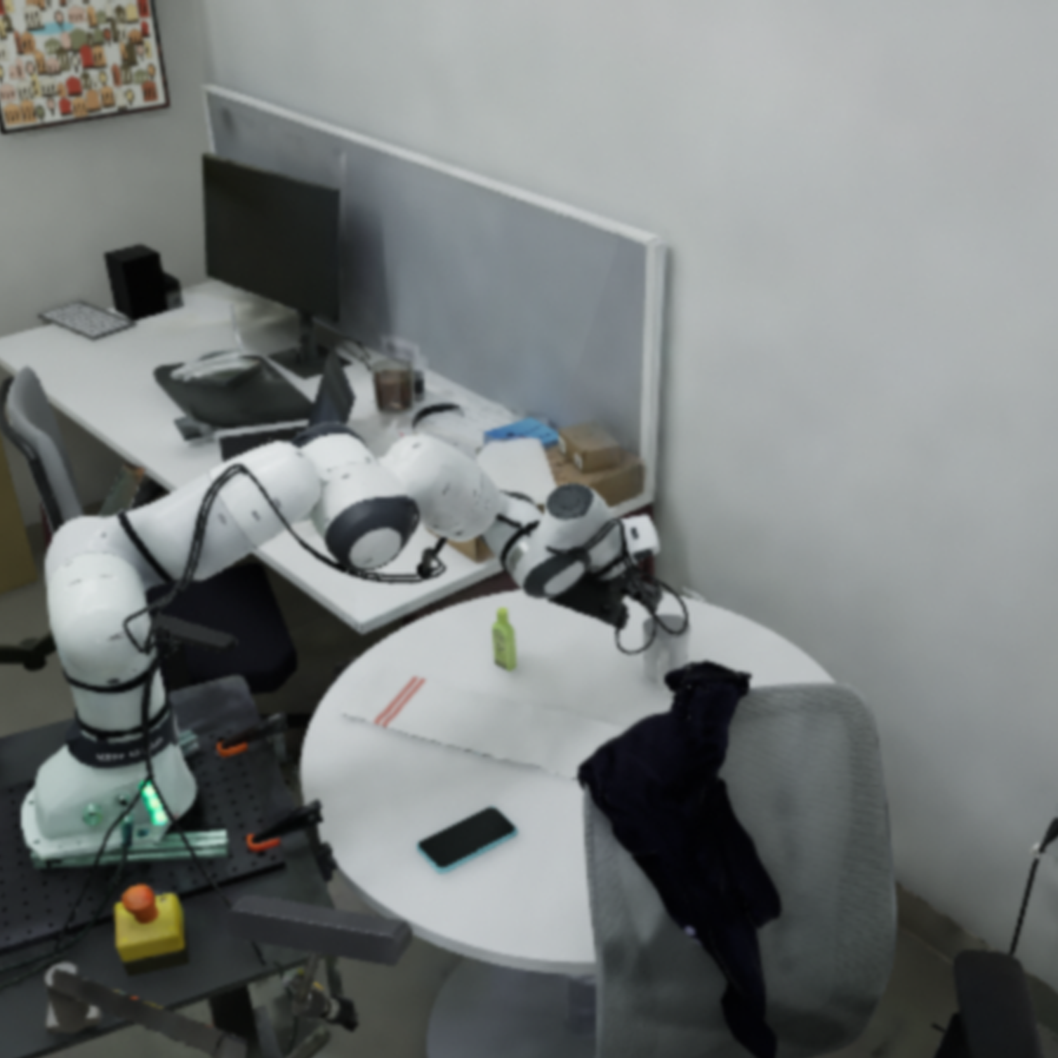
**Is the stop button located at column 142, row 920 more than 0.065 metres wide, edge to edge? Yes or no?**
yes

**how far away is the stop button located at column 142, row 920 from the camera in this shot
Answer in meters.**
about 1.54 metres

**Out of the white towel located at column 536, row 729 and the black jacket located at column 722, row 910, which is closer in?**
the black jacket

